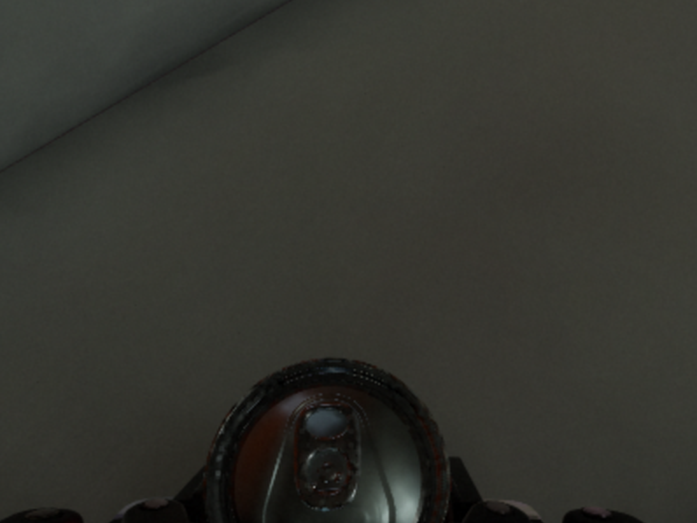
Operator: What's the extra depth of the spot at (545,114) beyond the spot at (77,268), in mm? Reply in plain English.
Robot: Looks like 50 mm.
Operator: What distance separates the spot at (249,361) from the camera, in mm? Reply in plain English.
Robot: Maybe 250 mm.
Operator: how far away is the spot at (289,506) from the spot at (77,268)
In mm, please. Reply in plain English.
Robot: approx 202 mm
Operator: Along the viewing direction, how far away is the spot at (289,506), in mm? Reply in plain English.
Robot: Somewhere near 121 mm.
Operator: Is the separation between the spot at (310,438) and the camera under 89 mm? Write 1 for yes and 0 for no.
Robot: 0
Operator: Say the depth of the spot at (384,303). In mm, please. Reply in plain English.
Robot: That's 264 mm.
